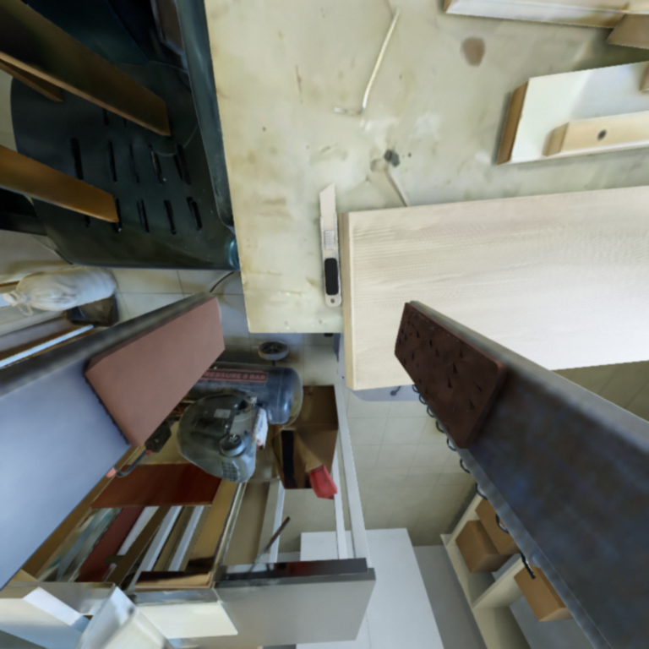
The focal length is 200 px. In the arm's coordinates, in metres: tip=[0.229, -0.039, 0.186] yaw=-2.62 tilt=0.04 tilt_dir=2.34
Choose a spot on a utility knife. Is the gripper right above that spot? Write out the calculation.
Utility knife: pixel (330, 232)
Spot straight below the gripper: (314, 262)
Error right in the image ≈ 0.020 m
Error up in the image ≈ 0.038 m
Image right, in the arm's axes = (cos(yaw), sin(yaw)) = (cos(-2.62), sin(-2.62)) = (-0.867, -0.498)
Image up, in the arm's axes = (-sin(yaw), cos(yaw)) = (0.498, -0.867)
Move = error right × image right + error up × image up = 0.020 × (-0.867, -0.498) + 0.038 × (0.498, -0.867) = (0.002, -0.043) m
Target = tip + move = (0.229, -0.039) + (0.002, -0.043) = (0.231, -0.082) m
Distance to move = √(0.002² + (-0.043)²) = 0.043 m
Lined up (within 0.02 m)? 0.043 ≥ 0.02, so no
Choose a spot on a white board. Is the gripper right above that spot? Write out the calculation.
White board: pixel (541, 122)
Spot straight below the gripper: (314, 262)
Error right in the image ≈ 0.235 m
Error up in the image ≈ 0.156 m
Image right, in the arm's axes = (cos(yaw), sin(yaw)) = (cos(-2.62), sin(-2.62)) = (-0.867, -0.498)
Image up, in the arm's axes = (-sin(yaw), cos(yaw)) = (0.498, -0.867)
Move = error right × image right + error up × image up = 0.235 × (-0.867, -0.498) + 0.156 × (0.498, -0.867) = (-0.126, -0.252) m
Target = tip + move = (0.229, -0.039) + (-0.126, -0.252) = (0.103, -0.291) m
Distance to move = √((-0.126)² + (-0.252)²) = 0.282 m
Lined up (within 0.02 m)? 0.282 ≥ 0.02, so no
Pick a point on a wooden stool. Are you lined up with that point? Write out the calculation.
Wooden stool: pixel (50, 65)
Spot straight below the gripper: (314, 262)
Error right in the image ≈ -0.293 m
Error up in the image ≈ 0.186 m
Image right, in the arm's axes = (cos(yaw), sin(yaw)) = (cos(-2.62), sin(-2.62)) = (-0.867, -0.498)
Image up, in the arm's axes = (-sin(yaw), cos(yaw)) = (0.498, -0.867)
Move = error right × image right + error up × image up = -0.293 × (-0.867, -0.498) + 0.186 × (0.498, -0.867) = (0.347, -0.015) m
Target = tip + move = (0.229, -0.039) + (0.347, -0.015) = (0.576, -0.054) m
Distance to move = √(0.347² + (-0.015)²) = 0.347 m
Lined up (within 0.02 m)? 0.347 ≥ 0.02, so no
